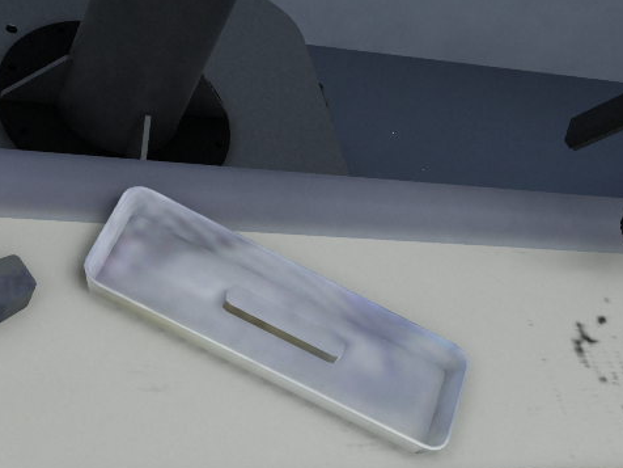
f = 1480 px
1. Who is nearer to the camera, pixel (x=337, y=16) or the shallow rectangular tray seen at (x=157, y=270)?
the shallow rectangular tray seen at (x=157, y=270)
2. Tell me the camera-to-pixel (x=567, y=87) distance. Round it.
approximately 2.5 m
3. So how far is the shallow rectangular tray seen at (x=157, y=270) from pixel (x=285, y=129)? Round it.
approximately 0.8 m
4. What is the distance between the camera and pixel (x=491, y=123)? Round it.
approximately 2.3 m
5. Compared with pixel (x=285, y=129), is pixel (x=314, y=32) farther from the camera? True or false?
true
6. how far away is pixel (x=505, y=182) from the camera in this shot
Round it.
approximately 2.2 m
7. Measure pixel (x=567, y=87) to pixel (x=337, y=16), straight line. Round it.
approximately 0.5 m
